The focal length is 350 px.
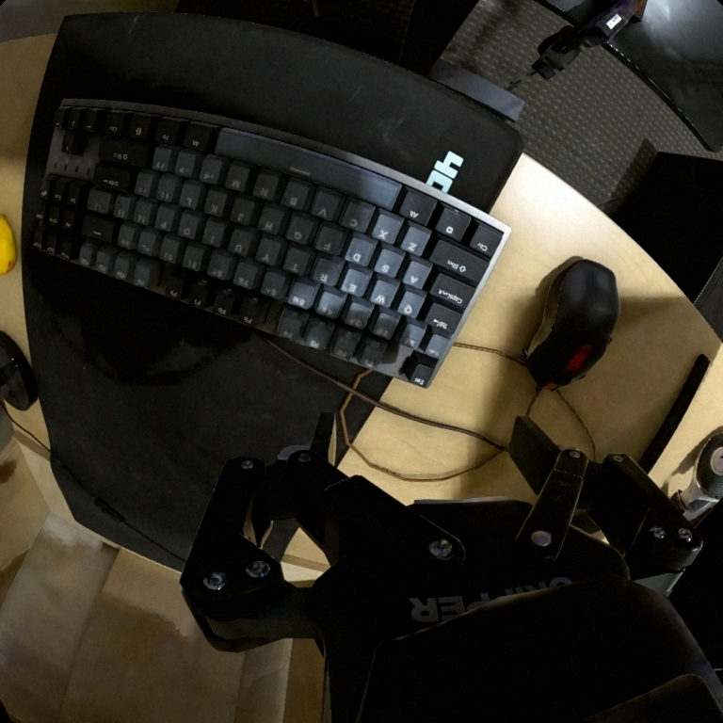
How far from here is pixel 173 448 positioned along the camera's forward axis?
0.35 m

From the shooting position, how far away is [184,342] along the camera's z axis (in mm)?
277

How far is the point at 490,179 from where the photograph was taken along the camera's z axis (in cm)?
20.3

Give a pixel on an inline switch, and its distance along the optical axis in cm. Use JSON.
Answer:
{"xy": [108, 509], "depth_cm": 40.8}

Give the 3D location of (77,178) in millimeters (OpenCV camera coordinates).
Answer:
(-216, -139, 177)

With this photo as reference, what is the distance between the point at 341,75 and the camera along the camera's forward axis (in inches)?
6.68

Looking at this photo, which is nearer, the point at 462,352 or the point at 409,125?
the point at 409,125

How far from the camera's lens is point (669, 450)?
34.9 cm

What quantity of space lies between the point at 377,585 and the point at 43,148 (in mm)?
387

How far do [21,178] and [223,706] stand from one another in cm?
81.1

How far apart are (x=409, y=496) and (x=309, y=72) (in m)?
0.41

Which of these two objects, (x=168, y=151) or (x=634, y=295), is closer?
(x=168, y=151)

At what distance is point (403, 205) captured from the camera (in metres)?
0.19

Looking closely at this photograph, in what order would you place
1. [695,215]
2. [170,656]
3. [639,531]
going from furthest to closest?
[695,215]
[170,656]
[639,531]

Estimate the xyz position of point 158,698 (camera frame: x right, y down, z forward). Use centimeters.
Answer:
(-35.0, 58.1, 32.4)

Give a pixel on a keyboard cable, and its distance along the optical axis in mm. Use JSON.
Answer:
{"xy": [262, 334], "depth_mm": 264}

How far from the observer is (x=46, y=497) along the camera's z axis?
46.0 centimetres

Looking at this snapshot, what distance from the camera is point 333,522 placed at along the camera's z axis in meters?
0.09

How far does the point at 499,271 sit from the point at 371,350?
11.3 centimetres
